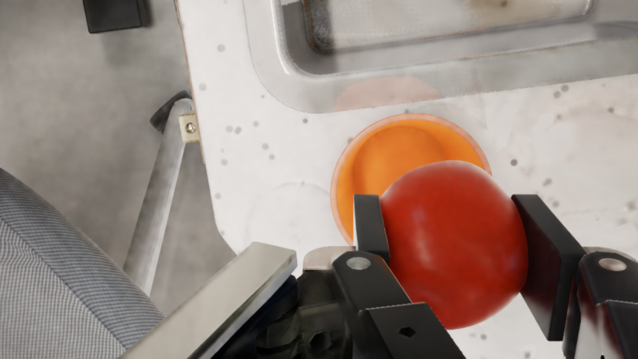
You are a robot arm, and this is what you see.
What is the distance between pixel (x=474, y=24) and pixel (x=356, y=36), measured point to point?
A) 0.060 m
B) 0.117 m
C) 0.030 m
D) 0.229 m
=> A) 0.060 m
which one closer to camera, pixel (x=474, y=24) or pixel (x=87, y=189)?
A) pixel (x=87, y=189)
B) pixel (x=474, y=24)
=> B) pixel (x=474, y=24)
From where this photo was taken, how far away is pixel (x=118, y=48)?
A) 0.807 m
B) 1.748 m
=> A) 0.807 m
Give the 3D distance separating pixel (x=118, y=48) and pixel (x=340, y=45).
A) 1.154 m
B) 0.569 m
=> B) 0.569 m
